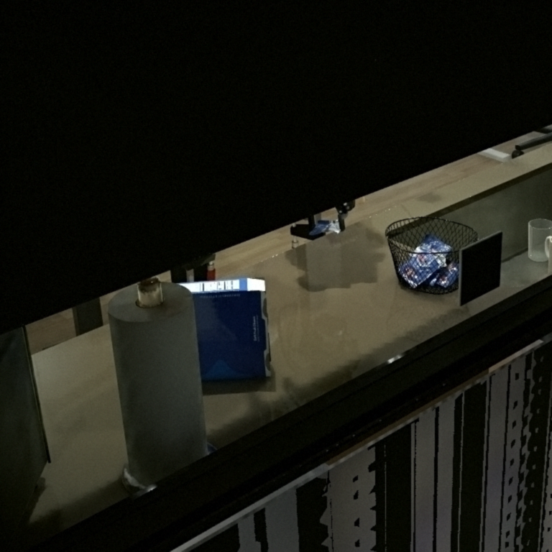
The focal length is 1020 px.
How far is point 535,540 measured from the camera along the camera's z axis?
223.9 cm

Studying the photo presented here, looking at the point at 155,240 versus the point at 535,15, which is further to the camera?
the point at 535,15

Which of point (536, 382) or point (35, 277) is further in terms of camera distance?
point (536, 382)

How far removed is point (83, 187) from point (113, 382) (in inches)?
30.00

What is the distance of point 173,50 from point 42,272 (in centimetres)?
30.5

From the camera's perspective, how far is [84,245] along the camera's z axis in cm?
121.9

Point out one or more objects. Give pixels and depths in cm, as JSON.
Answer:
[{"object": "paper towel roll", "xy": [173, 367], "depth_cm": 148.7}, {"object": "glass", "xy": [545, 226], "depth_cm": 273.8}, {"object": "blue sachet", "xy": [322, 226], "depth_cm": 218.1}, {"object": "black basket", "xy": [402, 280], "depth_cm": 216.9}]

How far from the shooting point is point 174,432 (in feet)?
5.026

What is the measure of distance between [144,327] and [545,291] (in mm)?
823

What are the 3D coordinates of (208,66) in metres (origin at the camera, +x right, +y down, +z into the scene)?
(-0.083, -0.258, 1.253)

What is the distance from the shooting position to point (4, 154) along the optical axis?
1117 millimetres

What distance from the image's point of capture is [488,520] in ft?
6.867

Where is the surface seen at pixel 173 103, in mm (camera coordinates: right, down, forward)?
(-124, -209, 1237)

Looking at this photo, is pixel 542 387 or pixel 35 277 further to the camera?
pixel 542 387

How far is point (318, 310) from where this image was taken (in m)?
2.094

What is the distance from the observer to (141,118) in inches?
47.85

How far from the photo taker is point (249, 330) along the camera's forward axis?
6.034 ft

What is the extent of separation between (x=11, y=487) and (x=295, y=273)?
0.946 metres
